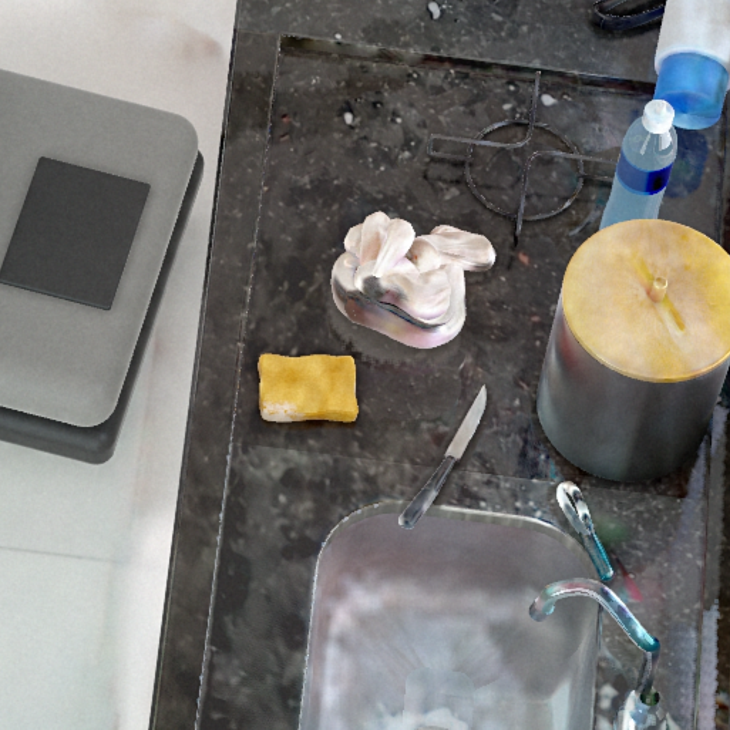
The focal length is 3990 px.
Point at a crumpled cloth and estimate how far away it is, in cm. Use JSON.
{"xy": [429, 296], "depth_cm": 422.4}
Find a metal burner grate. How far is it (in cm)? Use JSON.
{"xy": [430, 141], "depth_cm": 435.9}
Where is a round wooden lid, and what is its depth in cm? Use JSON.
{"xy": [653, 322], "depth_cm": 404.6}
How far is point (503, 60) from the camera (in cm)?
444.2
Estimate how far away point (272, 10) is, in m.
4.44
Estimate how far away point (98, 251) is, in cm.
508.6
